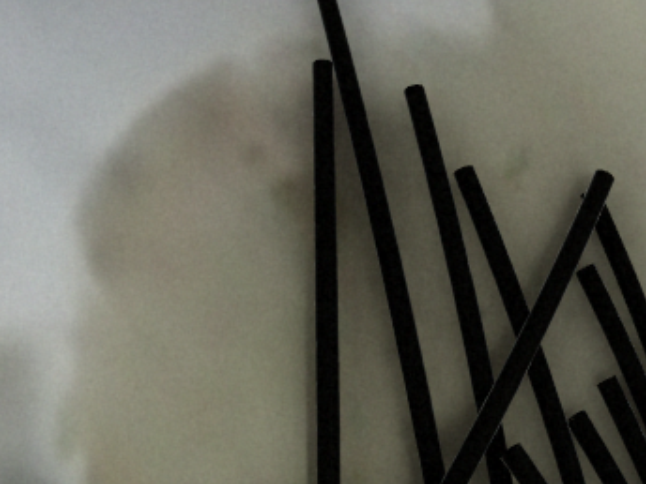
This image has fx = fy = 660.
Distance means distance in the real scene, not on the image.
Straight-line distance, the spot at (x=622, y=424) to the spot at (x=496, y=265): 1.5 inches.
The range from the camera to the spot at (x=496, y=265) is 4.7 inches.
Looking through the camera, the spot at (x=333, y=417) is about 4.4 inches away.
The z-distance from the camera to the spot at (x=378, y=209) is 4.8 inches.
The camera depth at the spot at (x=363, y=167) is 4.9 inches.
